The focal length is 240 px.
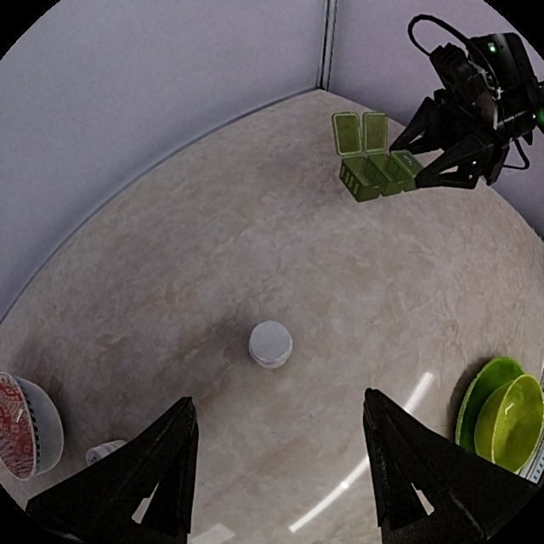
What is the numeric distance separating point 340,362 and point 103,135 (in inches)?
17.54

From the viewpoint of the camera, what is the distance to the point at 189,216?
0.938 ft

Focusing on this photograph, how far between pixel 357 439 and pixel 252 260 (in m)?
0.212

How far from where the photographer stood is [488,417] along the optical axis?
0.427 feet

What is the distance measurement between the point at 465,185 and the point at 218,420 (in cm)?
33.4

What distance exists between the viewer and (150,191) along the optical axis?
0.312 metres

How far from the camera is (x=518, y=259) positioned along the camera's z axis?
252 millimetres

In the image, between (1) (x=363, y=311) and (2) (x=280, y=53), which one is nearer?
(1) (x=363, y=311)

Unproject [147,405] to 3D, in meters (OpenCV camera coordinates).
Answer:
(-0.123, 0.132, 0.187)

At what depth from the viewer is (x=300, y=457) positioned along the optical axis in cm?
16.7

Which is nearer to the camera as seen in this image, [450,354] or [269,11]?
[450,354]

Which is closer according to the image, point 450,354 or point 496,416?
point 496,416

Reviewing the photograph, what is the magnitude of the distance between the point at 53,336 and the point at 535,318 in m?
0.714

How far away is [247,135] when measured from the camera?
367 mm

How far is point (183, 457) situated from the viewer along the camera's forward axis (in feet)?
0.228

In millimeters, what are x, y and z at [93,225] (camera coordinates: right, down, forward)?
(-274, -71, 289)

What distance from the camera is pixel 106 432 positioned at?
16.9cm

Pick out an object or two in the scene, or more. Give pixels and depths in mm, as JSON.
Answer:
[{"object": "white bowl", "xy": [55, 424], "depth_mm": 136}, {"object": "green pill organizer", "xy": [385, 173], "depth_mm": 211}]
